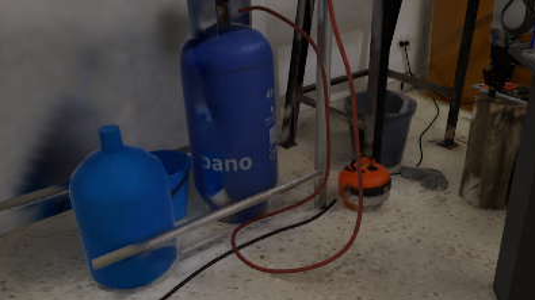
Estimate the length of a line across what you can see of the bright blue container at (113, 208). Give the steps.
Physical size ≈ 47.6 cm
Opposite edges: (103, 125), (143, 286)
Size in pixels = √((143 − 103)² + (286 − 125)²) = 166 px
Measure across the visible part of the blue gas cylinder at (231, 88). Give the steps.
Physical size ≈ 29.1 cm
Opposite edges: (182, 94), (274, 83)
Size in pixels = √((274 − 182)² + (94 − 83)²) = 93 px
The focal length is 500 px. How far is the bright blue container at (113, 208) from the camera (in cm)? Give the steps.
Distance = focal length × physical size / size in pixels = 500 × 47.6 / 166 = 143.4 cm
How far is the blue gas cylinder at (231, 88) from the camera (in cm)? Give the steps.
Distance = focal length × physical size / size in pixels = 500 × 29.1 / 93 = 156.5 cm
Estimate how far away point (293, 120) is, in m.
2.243
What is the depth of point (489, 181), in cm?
175.2
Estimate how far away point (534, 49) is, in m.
1.120
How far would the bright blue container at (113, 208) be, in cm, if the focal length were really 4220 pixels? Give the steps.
Distance = focal length × physical size / size in pixels = 4220 × 47.6 / 166 = 1210.1 cm
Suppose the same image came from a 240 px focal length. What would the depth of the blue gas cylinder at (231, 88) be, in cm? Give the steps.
Distance = focal length × physical size / size in pixels = 240 × 29.1 / 93 = 75.1 cm
